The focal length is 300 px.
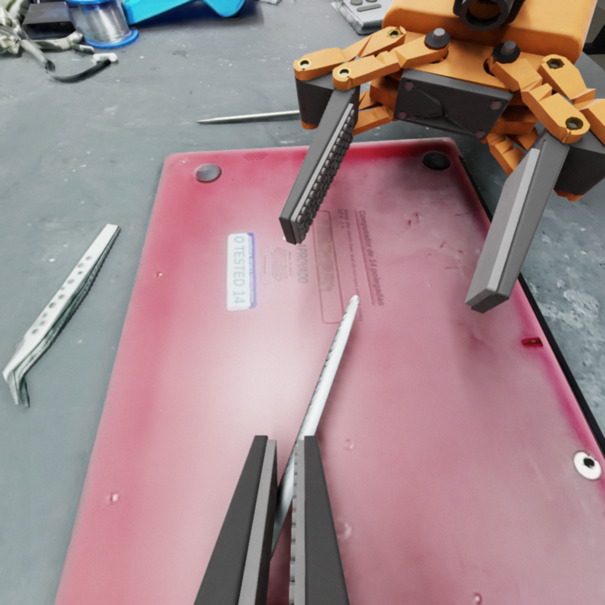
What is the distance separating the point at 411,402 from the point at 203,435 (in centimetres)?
9.3

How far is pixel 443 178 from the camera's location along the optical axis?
209 millimetres

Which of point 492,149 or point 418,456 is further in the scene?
point 492,149

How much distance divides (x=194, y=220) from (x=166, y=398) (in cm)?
11.0

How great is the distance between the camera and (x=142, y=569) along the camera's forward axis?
4.32 inches

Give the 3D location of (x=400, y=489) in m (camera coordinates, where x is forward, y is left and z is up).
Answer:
(0.121, -0.039, -0.074)

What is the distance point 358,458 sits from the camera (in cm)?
12.6

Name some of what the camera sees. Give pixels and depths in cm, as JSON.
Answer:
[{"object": "steel tweezers", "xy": [61, 301], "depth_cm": 17.7}]

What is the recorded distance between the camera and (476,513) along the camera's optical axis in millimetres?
116

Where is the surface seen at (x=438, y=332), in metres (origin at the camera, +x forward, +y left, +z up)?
(0.153, -0.068, -0.015)

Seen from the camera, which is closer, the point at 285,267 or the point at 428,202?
the point at 285,267

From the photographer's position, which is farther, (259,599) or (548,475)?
(548,475)

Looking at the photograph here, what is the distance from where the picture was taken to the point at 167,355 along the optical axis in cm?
14.9

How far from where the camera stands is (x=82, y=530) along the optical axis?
119 mm

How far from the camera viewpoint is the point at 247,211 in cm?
19.6

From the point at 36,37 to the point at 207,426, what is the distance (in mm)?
497

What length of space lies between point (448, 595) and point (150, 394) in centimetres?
13.9

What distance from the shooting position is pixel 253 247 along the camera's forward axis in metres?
0.181
